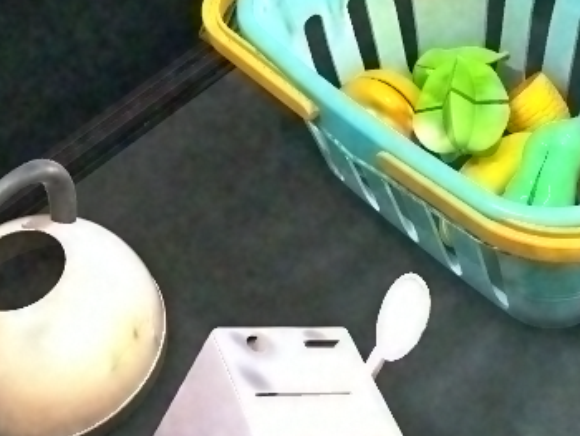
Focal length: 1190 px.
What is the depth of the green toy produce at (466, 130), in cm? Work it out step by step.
Actual span ~ 4.8 cm
Opposite edges: (412, 118), (501, 139)
Span in the image = sqrt((501 - 412)**2 + (139 - 118)**2) = 91 px
Distance from the camera = focal length * actual span / span in the image = 1190 * 4.8 / 91 = 62.8 cm
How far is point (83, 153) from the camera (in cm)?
71.8
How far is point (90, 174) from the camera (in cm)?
72.9
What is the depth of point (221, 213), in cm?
68.5
